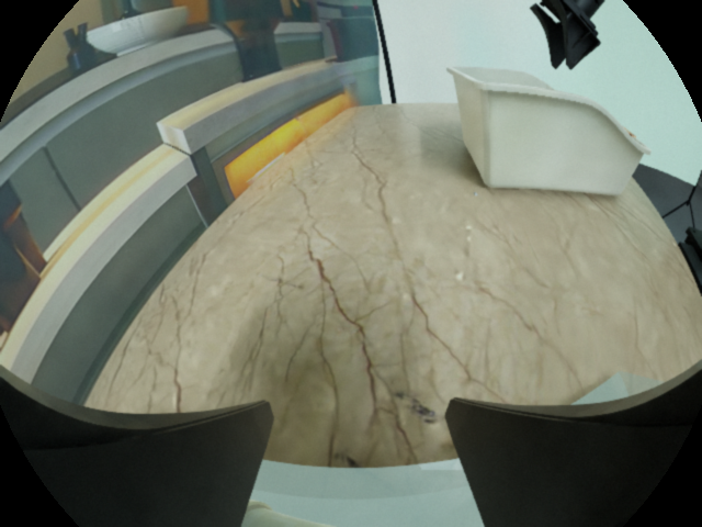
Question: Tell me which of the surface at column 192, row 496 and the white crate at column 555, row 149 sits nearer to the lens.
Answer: the surface at column 192, row 496

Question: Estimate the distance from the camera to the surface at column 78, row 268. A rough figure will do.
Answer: 17 centimetres

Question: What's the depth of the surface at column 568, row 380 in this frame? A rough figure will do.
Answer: 12 centimetres

